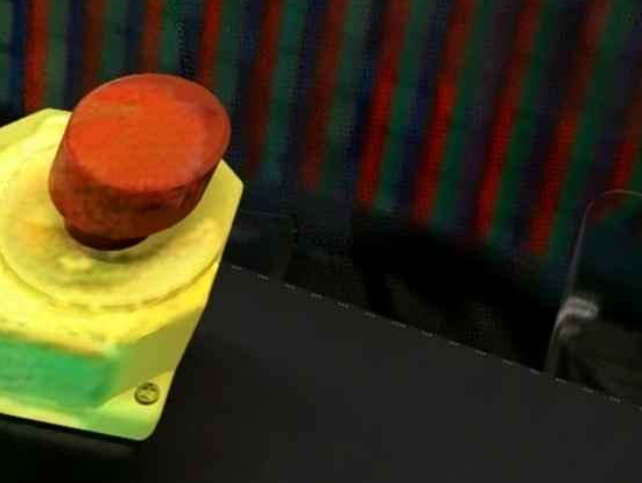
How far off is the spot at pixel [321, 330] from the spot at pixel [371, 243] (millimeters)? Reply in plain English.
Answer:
roughly 914 millimeters
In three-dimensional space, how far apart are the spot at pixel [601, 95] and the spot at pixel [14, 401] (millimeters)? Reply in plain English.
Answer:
Close to 921 millimeters.
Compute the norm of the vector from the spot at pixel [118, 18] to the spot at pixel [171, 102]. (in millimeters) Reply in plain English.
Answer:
I'd say 953 millimeters.
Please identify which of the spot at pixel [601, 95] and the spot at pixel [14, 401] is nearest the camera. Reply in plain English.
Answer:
Should be the spot at pixel [14, 401].
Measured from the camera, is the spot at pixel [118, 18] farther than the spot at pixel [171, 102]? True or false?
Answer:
True
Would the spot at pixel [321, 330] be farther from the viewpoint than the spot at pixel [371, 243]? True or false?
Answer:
False
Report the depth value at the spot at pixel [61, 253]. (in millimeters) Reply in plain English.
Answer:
Its depth is about 518 millimeters.
